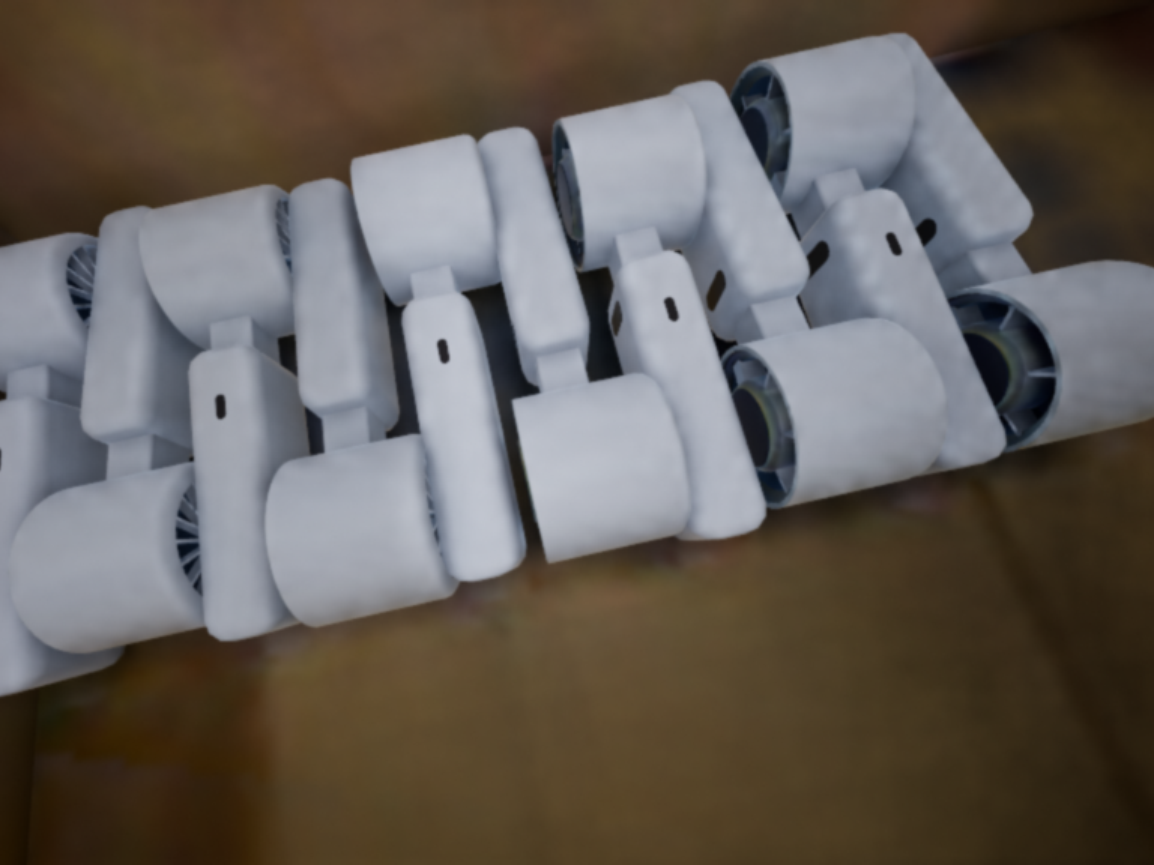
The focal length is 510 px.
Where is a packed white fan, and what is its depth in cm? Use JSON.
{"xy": [454, 244], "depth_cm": 18.4}
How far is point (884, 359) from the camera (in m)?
0.148
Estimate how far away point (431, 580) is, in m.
0.151
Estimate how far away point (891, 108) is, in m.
0.178
